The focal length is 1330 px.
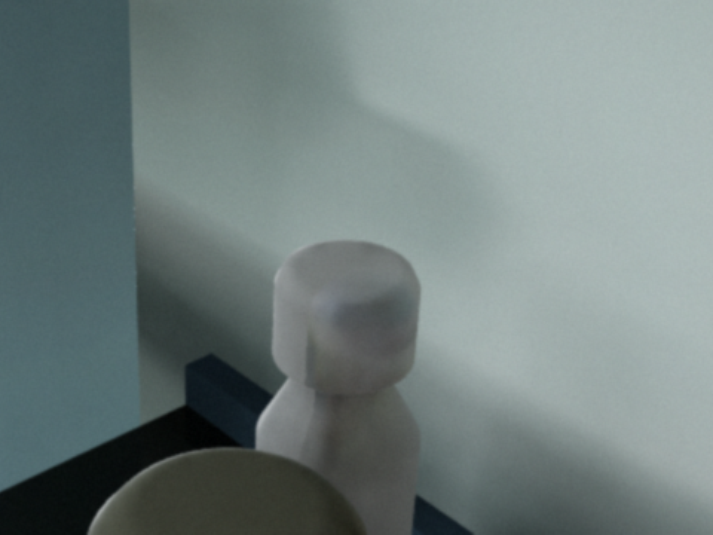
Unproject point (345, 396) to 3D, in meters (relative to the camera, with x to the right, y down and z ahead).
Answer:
(-0.005, 0.063, 0.652)

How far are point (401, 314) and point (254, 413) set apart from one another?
29.3cm

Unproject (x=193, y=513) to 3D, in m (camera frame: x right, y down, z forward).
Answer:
(-0.071, 0.107, 0.577)

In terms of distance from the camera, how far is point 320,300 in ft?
2.035

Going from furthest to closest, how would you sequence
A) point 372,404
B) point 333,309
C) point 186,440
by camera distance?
1. point 186,440
2. point 372,404
3. point 333,309

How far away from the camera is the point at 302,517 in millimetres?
579

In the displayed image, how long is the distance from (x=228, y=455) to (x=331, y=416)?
65 millimetres

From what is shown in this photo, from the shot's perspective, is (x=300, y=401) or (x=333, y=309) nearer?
(x=333, y=309)

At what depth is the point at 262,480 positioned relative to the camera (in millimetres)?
599

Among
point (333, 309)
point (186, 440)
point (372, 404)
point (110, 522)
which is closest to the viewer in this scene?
point (110, 522)

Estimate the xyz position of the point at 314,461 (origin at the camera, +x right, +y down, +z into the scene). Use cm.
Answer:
(-2.1, 9.6, 65.8)

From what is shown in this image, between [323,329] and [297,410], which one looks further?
[297,410]

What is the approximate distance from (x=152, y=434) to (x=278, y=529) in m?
0.371

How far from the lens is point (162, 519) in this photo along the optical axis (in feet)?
1.878

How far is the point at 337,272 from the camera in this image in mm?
639

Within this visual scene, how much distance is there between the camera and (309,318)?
0.623 meters

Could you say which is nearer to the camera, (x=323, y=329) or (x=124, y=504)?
(x=124, y=504)

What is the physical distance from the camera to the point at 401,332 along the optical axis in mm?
635

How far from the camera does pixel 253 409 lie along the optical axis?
90.1 centimetres

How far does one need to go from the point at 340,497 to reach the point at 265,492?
0.117 feet

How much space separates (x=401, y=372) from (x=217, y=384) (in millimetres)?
301

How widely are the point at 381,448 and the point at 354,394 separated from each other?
0.106 feet

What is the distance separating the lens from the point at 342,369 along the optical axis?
63.1 centimetres
